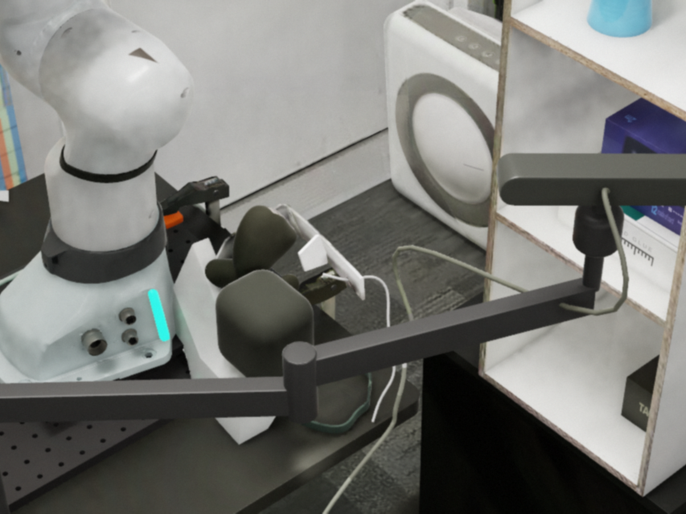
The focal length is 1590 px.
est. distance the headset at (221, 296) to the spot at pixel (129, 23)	0.28 m.
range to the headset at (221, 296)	1.57 m.
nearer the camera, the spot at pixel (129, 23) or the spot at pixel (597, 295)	The spot at pixel (129, 23).
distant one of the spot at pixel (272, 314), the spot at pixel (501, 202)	The spot at pixel (501, 202).
